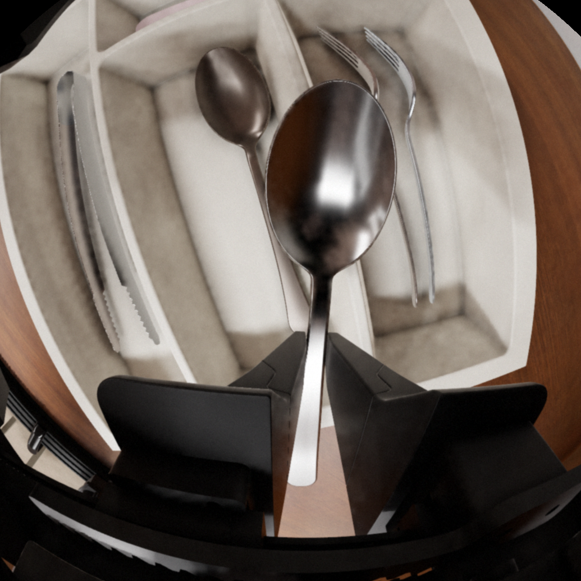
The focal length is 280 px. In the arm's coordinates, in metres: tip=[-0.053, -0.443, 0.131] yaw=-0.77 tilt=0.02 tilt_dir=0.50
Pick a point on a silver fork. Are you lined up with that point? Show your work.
Silver fork: at (406, 74)
Where the gripper would land: (306, 289)
Offset right in the image ~ 0.050 m
Offset up in the image ~ 0.143 m
Image right, in the arm's axes = (cos(yaw), sin(yaw)) = (cos(-0.77), sin(-0.77)) = (0.718, -0.696)
Image up, in the arm's axes = (-sin(yaw), cos(yaw)) = (0.696, 0.718)
Move = offset right * image right + offset up * image up = 0.050 * (0.718, -0.696) + 0.143 * (0.696, 0.718) = (0.135, 0.068) m
Goal = tip + move = (-0.053, -0.443) + (0.135, 0.068) = (0.082, -0.375) m
Length of the move = sqrt(0.135**2 + 0.068**2) = 0.151 m
Lined up (within 0.02 m)? 0.151 >= 0.02, so no
